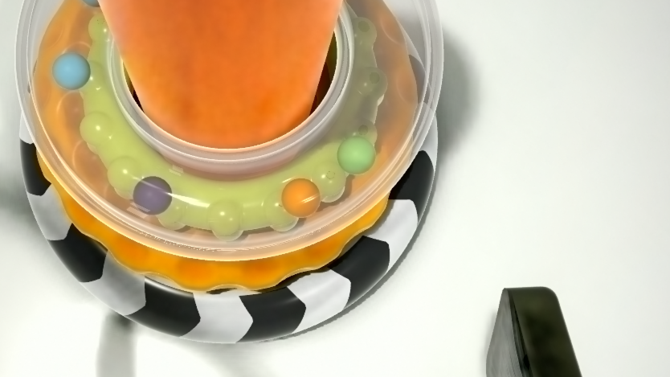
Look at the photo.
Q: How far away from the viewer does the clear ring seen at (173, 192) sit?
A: 15.9cm
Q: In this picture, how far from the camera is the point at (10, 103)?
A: 24.5cm
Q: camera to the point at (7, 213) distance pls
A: 23.8cm
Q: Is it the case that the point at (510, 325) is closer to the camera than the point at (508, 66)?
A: yes
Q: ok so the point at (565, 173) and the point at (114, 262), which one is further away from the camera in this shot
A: the point at (565, 173)
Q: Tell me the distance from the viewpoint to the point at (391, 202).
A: 22.1cm
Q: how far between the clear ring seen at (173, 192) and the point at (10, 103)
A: 10.8cm
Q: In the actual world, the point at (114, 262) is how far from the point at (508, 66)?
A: 12.1cm
